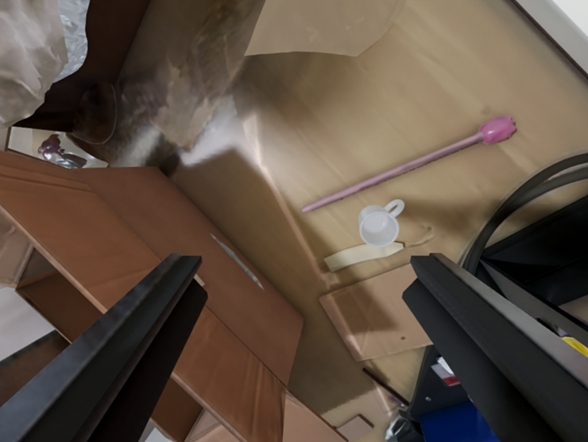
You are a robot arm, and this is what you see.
Q: Tell me the distance from the viewpoint to the spot at [74, 242].
A: 5.4 in
Q: What is the distance between the cream strip located at [369, 253] and the pink pen located at [494, 134], measured point to point?
A: 6.0 in
Q: Determine whether the pink pen located at [494, 134] is positioned at a distance of less than 4 in from the camera. (Y/N)
A: N
Q: Could you tell me how far apart the spot at [427, 319] and the spot at [74, 242] really are?
A: 7.6 in
Q: Distance of the cream strip located at [369, 253] from the lens?
A: 10.4 in
Q: Which would the camera see as farther away: the spot at [174, 301] or the spot at [228, 250]?
A: The spot at [228, 250]
Q: I'd like to know which is nearer the camera: the spot at [427, 319] or the spot at [113, 233].
A: The spot at [427, 319]
Q: Where along the depth axis is the spot at [283, 343], counting from the camera?
A: 9.6 in
